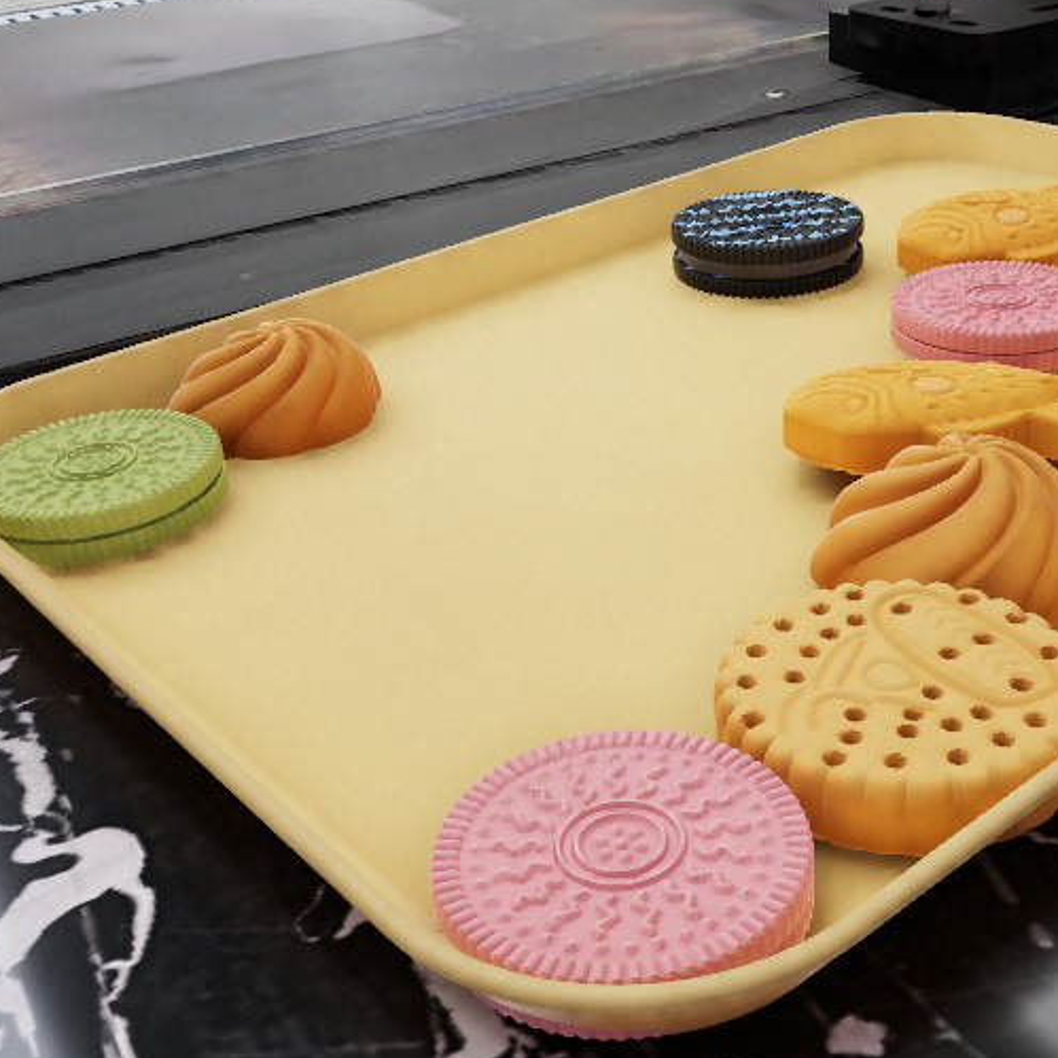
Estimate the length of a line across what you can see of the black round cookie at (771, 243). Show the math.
Real size ≈ 4.7 cm
Edges: (674, 243), (862, 243)
Size in pixels = 862 - 674 = 188 px
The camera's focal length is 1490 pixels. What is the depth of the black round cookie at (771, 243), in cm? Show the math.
Depth = focal length · real size / size in pixels = 1490 · 4.7 / 188 = 37.2 cm
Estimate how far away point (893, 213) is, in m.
0.398
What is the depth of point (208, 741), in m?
0.189
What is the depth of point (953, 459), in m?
0.229
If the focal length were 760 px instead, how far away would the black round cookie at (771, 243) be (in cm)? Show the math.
Depth = focal length · real size / size in pixels = 760 · 4.7 / 188 = 19.0 cm
